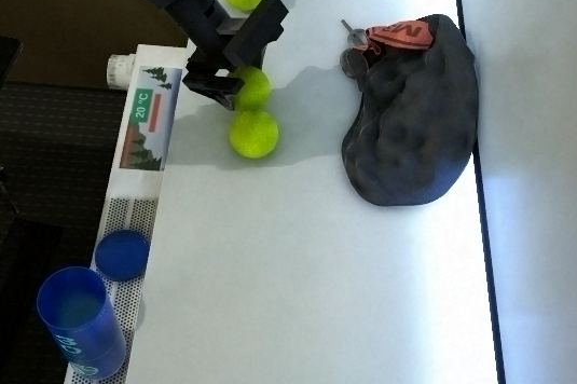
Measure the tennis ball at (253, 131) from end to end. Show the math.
Physical size ≈ 6.3 cm
Opposite edges: (253, 109), (253, 157)
Apparent size = 157 − 109 = 48 px
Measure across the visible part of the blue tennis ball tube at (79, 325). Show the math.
Physical size ≈ 7.3 cm
Opposite edges: (53, 335), (114, 312)
Apparent size = √((114 − 53)² + (335 − 312)²) = 65 px
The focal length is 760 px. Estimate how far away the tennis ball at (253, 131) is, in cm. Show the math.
Distance from the camera = focal length × physical size / apparent size = 760 × 6.3 / 48 = 99.8 cm
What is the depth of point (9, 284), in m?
1.59
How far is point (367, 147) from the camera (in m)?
1.04
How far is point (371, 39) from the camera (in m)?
1.12
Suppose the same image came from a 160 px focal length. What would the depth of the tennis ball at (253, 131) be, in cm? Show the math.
Distance from the camera = focal length × physical size / apparent size = 160 × 6.3 / 48 = 21.0 cm
